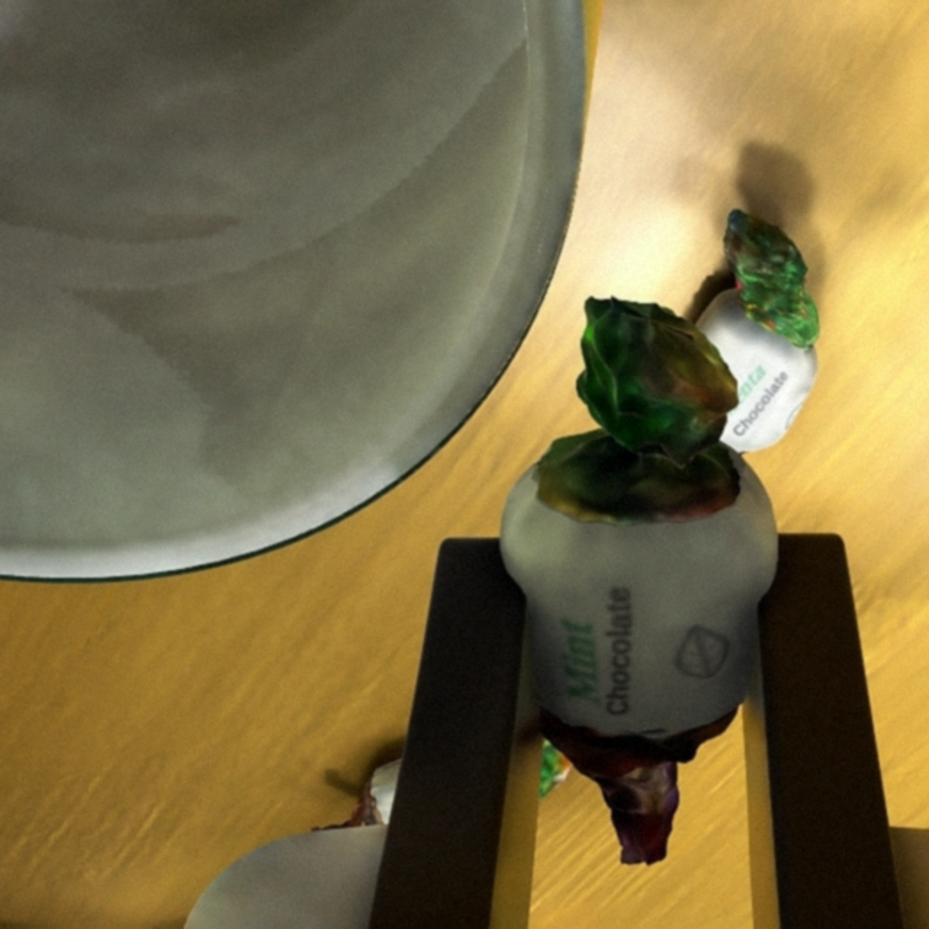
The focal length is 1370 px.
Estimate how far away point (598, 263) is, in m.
0.22
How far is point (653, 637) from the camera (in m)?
0.10
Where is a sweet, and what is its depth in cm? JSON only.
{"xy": [651, 517], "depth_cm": 9.6}
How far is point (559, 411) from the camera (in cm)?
24.3
